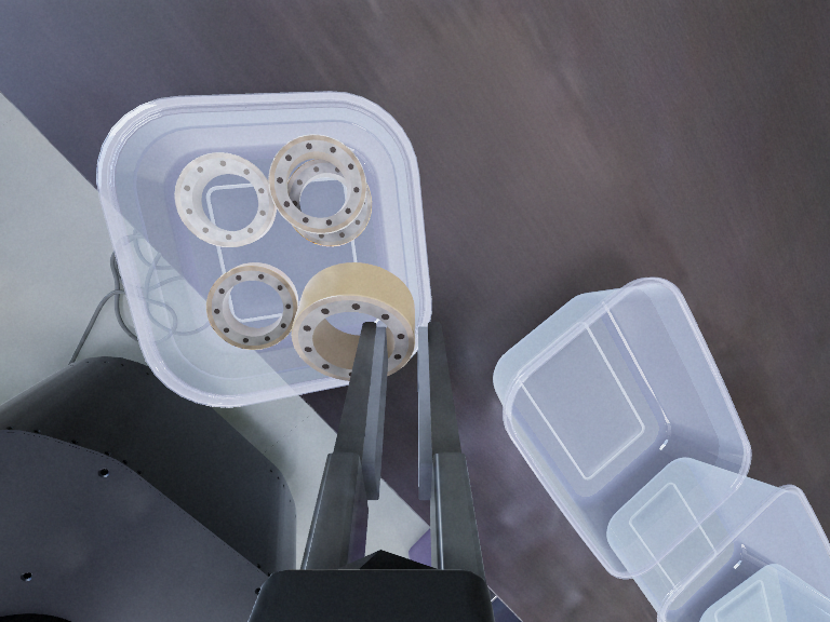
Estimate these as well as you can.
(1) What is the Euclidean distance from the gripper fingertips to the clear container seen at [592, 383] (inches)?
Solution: ~7.6 in
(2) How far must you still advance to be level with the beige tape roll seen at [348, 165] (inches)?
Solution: ~3.1 in
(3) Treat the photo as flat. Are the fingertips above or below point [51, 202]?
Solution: below
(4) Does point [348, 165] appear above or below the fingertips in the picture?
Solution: above
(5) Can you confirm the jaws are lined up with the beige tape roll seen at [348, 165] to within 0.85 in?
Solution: no
